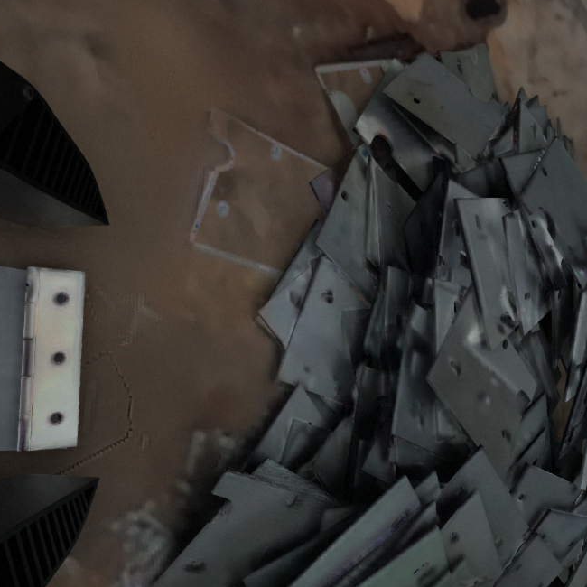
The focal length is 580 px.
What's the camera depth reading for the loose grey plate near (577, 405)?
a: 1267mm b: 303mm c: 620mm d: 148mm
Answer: b
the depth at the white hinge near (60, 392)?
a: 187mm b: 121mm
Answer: a
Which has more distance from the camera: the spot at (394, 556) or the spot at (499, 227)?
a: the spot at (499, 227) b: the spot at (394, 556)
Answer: a
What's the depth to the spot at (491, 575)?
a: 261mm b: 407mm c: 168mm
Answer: a
